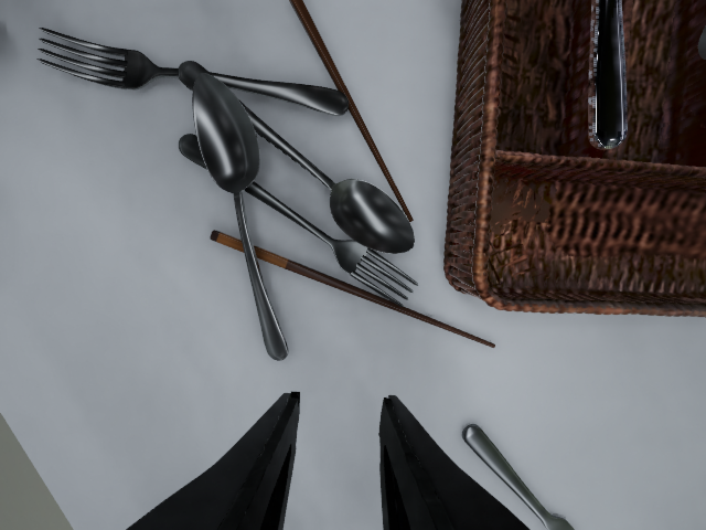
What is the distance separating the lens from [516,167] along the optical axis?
0.578 feet

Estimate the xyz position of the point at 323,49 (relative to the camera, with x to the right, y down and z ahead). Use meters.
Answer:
(-0.020, -0.148, 0.186)

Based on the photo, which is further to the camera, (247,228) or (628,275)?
(628,275)

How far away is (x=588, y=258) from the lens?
211 mm

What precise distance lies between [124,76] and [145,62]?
18 mm

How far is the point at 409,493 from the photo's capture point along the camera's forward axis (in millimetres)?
52

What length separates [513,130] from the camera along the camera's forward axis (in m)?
0.200

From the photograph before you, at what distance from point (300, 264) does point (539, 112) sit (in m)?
0.208

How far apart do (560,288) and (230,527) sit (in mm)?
249

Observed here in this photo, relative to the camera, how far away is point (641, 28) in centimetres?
20.0

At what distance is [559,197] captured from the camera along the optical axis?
0.675 ft

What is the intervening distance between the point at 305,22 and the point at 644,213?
288 millimetres

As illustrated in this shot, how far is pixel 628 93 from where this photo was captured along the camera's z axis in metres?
0.203

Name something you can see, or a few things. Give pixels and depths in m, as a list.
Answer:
- silver fork (135, 80): 0.184 m
- wooden chopstick (280, 258): 0.194 m
- silver knife (599, 133): 0.129 m
- silver spoon (223, 110): 0.173 m

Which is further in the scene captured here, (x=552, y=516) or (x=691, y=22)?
(x=552, y=516)

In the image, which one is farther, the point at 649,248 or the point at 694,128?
the point at 649,248

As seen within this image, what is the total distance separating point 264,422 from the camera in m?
0.068

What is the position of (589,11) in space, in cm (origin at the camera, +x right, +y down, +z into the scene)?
(15.8, -16.9, 18.2)
